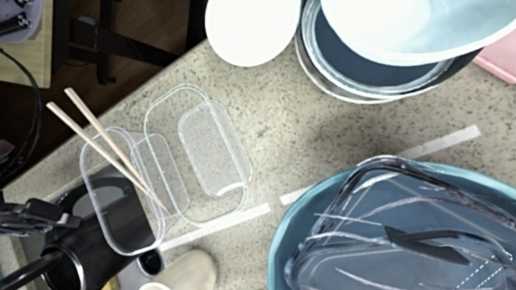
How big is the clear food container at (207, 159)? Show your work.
Actual span ≈ 19.9 cm
Edges: (172, 89), (227, 219)
Apparent span = sqrt((227 - 172)^2 + (219 - 89)^2) = 141 px
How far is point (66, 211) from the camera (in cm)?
42.6
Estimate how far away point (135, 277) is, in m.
0.66
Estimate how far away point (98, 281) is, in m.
0.40
